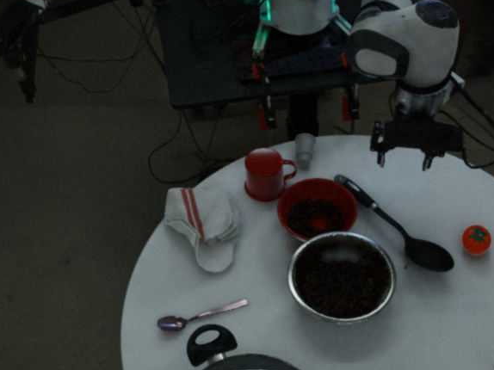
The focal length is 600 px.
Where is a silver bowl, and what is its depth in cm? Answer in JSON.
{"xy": [341, 240], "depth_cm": 115.6}
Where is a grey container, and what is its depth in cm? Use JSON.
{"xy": [302, 144], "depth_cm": 133.0}
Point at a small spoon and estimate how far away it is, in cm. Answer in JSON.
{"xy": [181, 323], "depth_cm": 112.1}
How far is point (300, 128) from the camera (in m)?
1.535
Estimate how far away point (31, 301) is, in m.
1.965
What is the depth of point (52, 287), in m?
1.995
